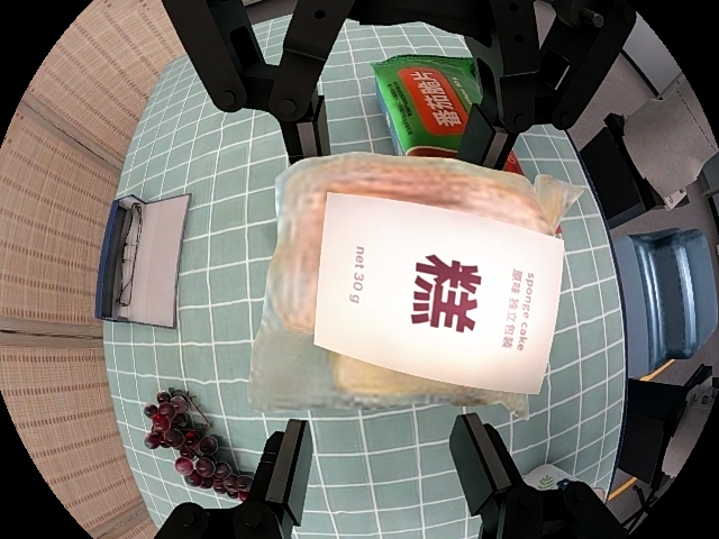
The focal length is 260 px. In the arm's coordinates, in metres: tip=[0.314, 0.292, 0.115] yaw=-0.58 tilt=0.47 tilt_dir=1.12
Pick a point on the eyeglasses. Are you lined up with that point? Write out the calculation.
Eyeglasses: at (129, 237)
Going straight down, the gripper lands at: (380, 374)
Offset right in the picture: about -0.310 m
Offset up in the picture: about 0.134 m
Picture right, in the arm's axes = (cos(yaw), sin(yaw)) = (cos(-0.58), sin(-0.58)) = (0.836, -0.548)
Picture up, in the arm's axes = (-sin(yaw), cos(yaw)) = (0.548, 0.836)
Move = offset right * picture right + offset up * picture up = -0.310 * (0.836, -0.548) + 0.134 * (0.548, 0.836) = (-0.186, 0.282) m
Goal = tip + move = (0.314, 0.292) + (-0.186, 0.282) = (0.128, 0.574) m
Length of the move = sqrt((-0.186)^2 + 0.282^2) = 0.338 m
Lined up (within 0.02 m)? 0.338 >= 0.02, so no
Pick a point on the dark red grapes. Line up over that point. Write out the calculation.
Dark red grapes: at (174, 438)
Going straight down, the gripper lands at: (380, 374)
Offset right in the picture: about -0.197 m
Offset up in the picture: about -0.081 m
Picture right, in the arm's axes = (cos(yaw), sin(yaw)) = (cos(-0.58), sin(-0.58)) = (0.836, -0.548)
Picture up, in the arm's axes = (-sin(yaw), cos(yaw)) = (0.548, 0.836)
Move = offset right * picture right + offset up * picture up = -0.197 * (0.836, -0.548) + (-0.081) * (0.548, 0.836) = (-0.209, 0.040) m
Goal = tip + move = (0.314, 0.292) + (-0.209, 0.040) = (0.105, 0.332) m
Length of the move = sqrt((-0.209)^2 + 0.040^2) = 0.213 m
Lined up already (within 0.02 m)? 0.213 >= 0.02, so no
